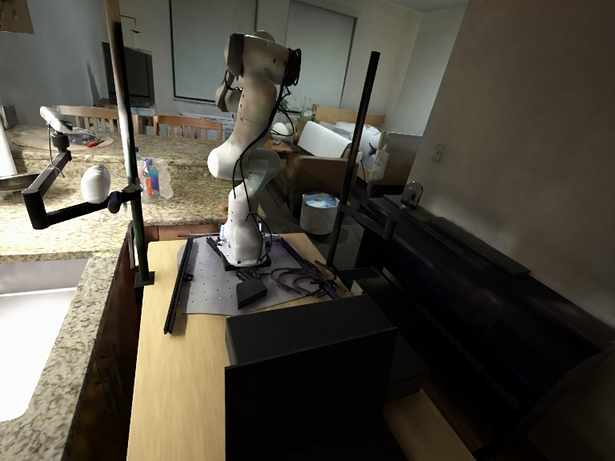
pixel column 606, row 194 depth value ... 1.3 m
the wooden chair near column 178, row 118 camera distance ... 2.1 m
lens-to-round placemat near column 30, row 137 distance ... 1.5 m
